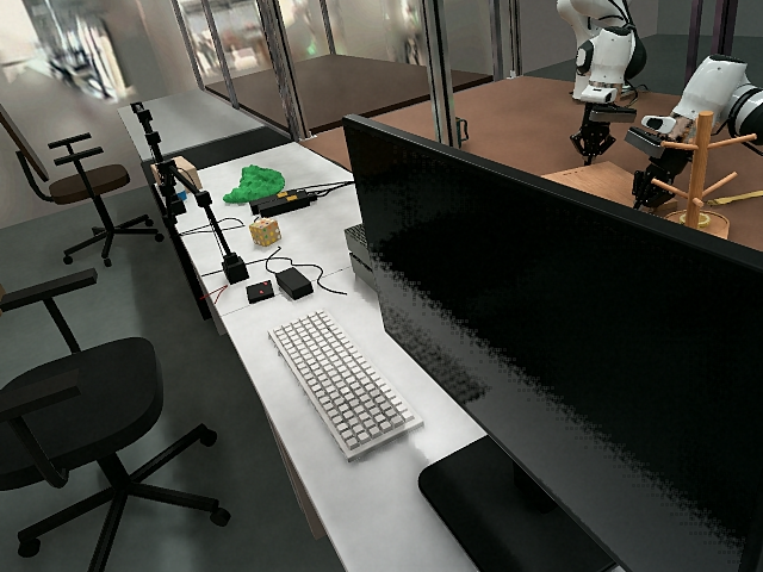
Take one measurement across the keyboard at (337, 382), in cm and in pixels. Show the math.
Real size ≈ 13.1 cm
Endpoints: (310, 399), (371, 361)
Size in pixels = √((371 - 310)² + (399 - 361)²) = 72 px
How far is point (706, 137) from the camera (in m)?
1.012
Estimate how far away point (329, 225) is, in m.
1.610
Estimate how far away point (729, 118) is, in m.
1.161
